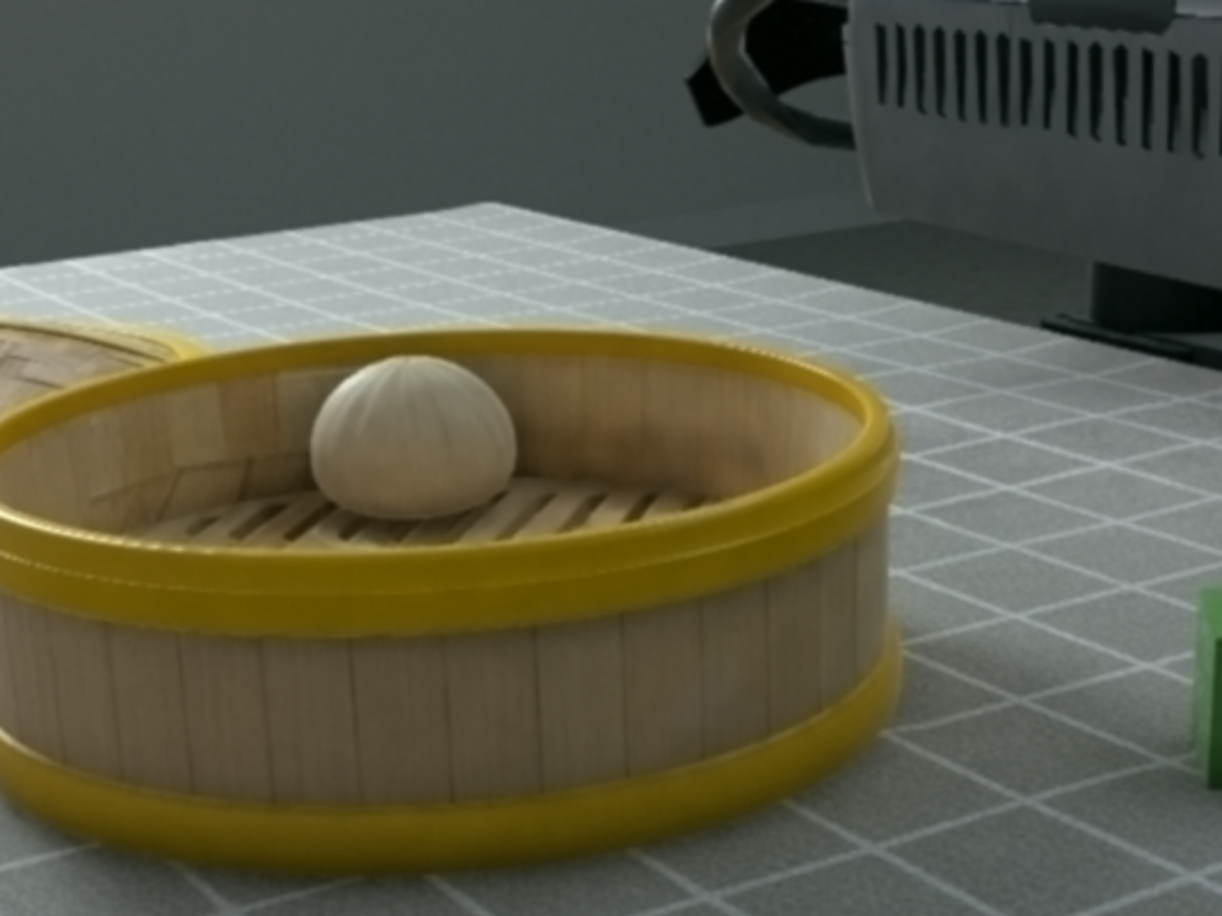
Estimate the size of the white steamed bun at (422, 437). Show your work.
Actual size ≈ 5.2 cm
Opposite edges: (312, 437), (513, 437)
Size in pixels = 513 − 312 = 201 px
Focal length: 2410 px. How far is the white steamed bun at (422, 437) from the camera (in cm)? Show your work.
Distance from the camera = focal length × actual size ÷ size in pixels = 2410 × 5.2 ÷ 201 = 62.3 cm
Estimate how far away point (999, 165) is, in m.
0.199
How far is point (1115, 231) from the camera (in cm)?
18.9
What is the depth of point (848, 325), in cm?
95.5
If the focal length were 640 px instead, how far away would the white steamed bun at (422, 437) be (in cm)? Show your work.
Distance from the camera = focal length × actual size ÷ size in pixels = 640 × 5.2 ÷ 201 = 16.6 cm
